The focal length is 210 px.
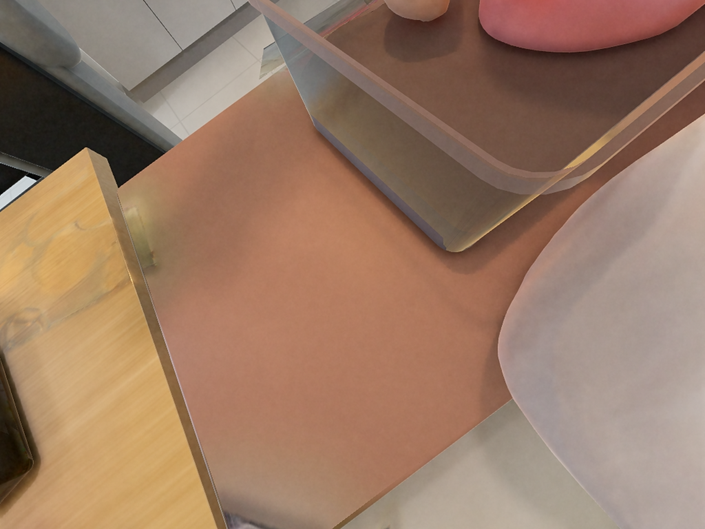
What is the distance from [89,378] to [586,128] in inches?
19.23

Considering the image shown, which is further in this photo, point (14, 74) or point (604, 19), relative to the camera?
point (14, 74)

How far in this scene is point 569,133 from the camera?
0.465ft

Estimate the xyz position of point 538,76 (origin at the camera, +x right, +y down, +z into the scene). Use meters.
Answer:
(0.142, -0.143, 0.157)

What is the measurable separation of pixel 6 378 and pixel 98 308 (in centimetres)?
12.6

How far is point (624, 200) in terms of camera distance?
0.255ft

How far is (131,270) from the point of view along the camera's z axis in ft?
0.811

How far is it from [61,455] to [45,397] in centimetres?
6.6

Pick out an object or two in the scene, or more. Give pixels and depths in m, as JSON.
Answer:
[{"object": "clear storage box", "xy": [474, 190], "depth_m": 0.097}]

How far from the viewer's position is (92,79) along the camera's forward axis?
0.372m

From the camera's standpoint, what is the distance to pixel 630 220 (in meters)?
0.067

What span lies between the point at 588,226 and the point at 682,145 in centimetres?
3.3

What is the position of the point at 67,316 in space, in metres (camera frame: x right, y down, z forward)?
(-0.334, 0.061, 0.242)

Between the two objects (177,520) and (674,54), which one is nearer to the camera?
(674,54)

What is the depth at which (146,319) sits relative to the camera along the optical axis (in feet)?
0.728

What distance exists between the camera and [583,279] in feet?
0.230

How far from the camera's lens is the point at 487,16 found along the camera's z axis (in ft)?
0.538

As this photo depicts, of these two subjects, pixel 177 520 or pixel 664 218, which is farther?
pixel 177 520
